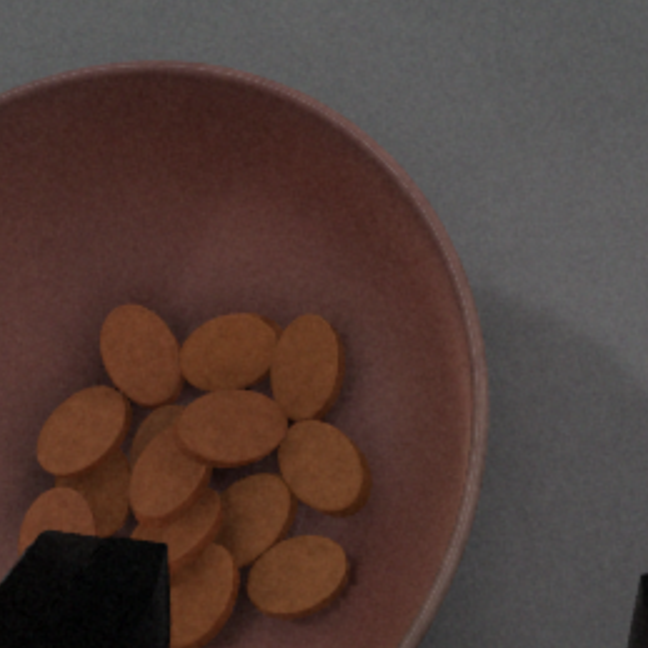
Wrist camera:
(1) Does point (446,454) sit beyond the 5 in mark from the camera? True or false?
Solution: true
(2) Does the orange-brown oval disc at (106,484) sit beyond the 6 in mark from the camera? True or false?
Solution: true
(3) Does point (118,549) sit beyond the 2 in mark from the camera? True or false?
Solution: true
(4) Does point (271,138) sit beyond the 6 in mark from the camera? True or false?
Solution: true
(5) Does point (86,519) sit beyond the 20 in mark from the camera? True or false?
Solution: false
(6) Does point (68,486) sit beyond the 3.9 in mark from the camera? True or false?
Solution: true
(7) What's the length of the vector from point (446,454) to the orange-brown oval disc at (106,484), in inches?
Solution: 3.0
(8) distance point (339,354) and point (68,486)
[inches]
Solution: 2.5
